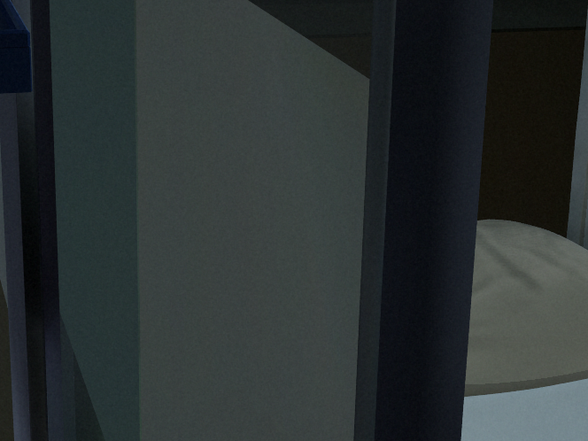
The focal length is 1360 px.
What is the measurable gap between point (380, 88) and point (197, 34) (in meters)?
0.736

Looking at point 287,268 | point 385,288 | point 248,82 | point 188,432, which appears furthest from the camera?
point 188,432

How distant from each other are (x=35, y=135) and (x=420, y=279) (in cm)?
229.2

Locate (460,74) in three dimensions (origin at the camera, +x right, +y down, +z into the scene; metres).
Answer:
(0.112, -0.097, 0.914)

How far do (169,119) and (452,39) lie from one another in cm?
95.5

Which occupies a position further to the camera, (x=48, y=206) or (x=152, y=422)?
(x=48, y=206)

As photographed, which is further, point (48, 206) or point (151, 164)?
point (48, 206)

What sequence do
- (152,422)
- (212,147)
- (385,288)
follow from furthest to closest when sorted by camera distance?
(152,422), (212,147), (385,288)

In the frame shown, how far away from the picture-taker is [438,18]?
896mm

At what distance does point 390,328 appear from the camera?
0.961 metres

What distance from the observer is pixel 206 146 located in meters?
1.616

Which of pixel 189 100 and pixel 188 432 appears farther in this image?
pixel 188 432

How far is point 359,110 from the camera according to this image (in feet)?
3.551

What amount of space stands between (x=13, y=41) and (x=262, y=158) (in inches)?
16.18

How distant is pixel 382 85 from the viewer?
36.18 inches

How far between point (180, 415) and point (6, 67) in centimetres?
95.7

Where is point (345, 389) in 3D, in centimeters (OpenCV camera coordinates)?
(4.4, 14.4, 116.6)

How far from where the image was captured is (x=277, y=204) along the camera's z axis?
4.378 ft

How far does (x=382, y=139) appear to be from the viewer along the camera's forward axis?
3.034 ft

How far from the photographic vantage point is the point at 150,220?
2004 millimetres

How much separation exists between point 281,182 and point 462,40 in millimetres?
437

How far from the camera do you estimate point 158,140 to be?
1.901 metres

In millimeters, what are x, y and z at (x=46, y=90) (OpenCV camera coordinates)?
(-558, -292, 3082)
